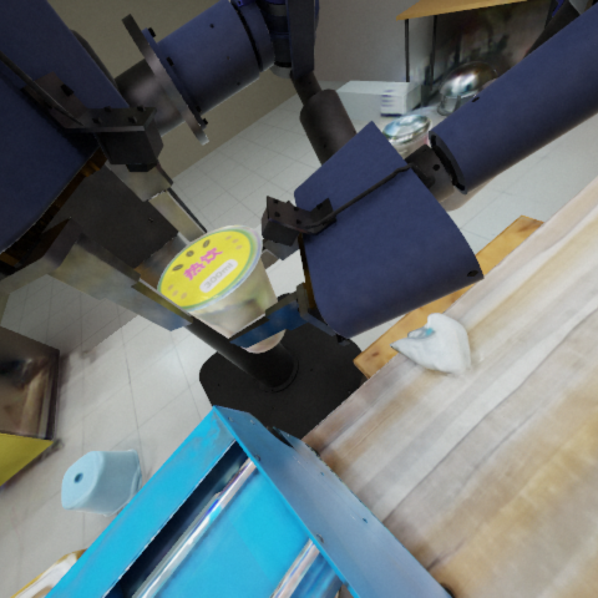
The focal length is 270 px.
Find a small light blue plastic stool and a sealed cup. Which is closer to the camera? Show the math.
Small light blue plastic stool: pixel (110, 475), depth ≈ 131.0 cm
Sealed cup: pixel (201, 278), depth ≈ 19.7 cm
Compare the depths: 19.7 < 131.0
Closer: sealed cup
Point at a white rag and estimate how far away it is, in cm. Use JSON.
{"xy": [445, 333], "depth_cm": 55.9}
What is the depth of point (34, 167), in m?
0.107
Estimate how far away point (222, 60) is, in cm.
39.9
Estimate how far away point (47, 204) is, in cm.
10.7
